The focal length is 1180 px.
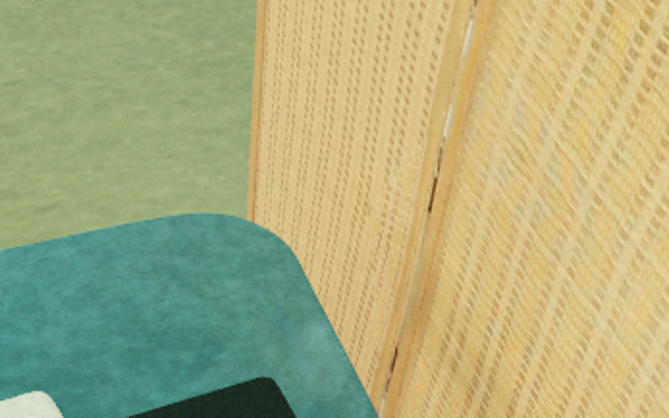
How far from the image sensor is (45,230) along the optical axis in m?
2.26

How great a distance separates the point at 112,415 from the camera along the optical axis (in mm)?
964

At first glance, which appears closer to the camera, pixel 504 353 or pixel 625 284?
pixel 625 284

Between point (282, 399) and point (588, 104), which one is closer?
point (588, 104)

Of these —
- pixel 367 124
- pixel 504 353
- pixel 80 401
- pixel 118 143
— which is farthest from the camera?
pixel 118 143

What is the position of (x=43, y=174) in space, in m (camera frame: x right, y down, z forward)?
(-0.601, -0.072, 2.402)

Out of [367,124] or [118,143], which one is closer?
[367,124]

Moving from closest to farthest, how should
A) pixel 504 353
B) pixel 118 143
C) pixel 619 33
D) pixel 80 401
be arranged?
pixel 619 33
pixel 80 401
pixel 504 353
pixel 118 143

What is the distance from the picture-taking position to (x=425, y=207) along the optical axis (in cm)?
113.9

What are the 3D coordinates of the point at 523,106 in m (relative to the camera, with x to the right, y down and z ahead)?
(0.146, -0.079, 0.940)

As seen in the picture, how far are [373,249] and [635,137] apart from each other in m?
0.52

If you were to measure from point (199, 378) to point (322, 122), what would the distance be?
1.538ft

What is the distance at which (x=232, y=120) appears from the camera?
2616 millimetres

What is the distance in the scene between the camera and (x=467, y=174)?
1051mm

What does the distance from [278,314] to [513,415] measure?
0.23 metres

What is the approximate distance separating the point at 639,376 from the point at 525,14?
283 millimetres

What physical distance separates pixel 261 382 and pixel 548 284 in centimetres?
25.4

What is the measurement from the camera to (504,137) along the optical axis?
0.98m

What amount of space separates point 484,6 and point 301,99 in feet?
1.68

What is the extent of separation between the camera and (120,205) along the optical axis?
7.689 ft

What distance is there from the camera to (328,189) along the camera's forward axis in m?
1.41

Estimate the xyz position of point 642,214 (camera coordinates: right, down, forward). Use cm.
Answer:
(20.5, 0.4, 81.0)

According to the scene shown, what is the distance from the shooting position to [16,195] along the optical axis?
2.34 m
